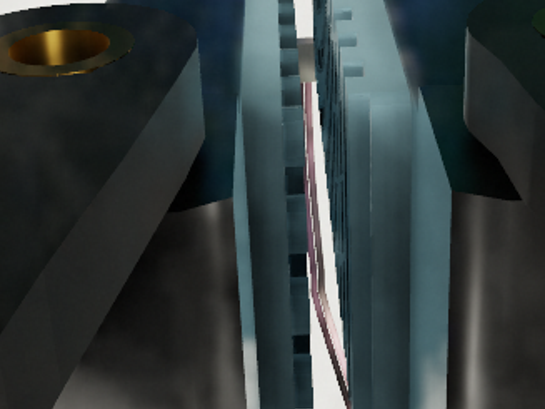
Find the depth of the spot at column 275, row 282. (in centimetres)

6.1cm

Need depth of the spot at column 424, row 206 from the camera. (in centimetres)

5.3cm

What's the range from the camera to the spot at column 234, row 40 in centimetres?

6.1cm

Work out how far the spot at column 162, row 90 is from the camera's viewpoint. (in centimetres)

4.1cm

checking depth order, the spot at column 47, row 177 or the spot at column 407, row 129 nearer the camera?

The spot at column 47, row 177

